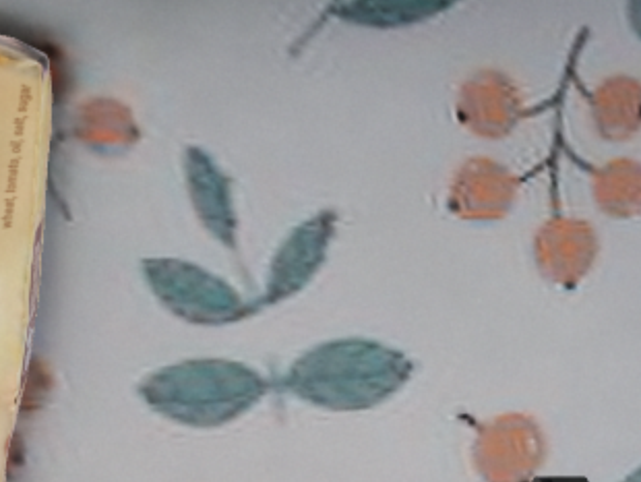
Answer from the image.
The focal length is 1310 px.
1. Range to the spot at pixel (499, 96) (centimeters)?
36.3 cm
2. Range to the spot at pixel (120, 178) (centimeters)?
36.3 cm
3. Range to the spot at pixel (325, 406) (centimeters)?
38.9 cm
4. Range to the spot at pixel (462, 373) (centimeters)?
38.8 cm
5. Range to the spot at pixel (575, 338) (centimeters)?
38.7 cm
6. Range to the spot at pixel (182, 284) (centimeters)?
37.4 cm
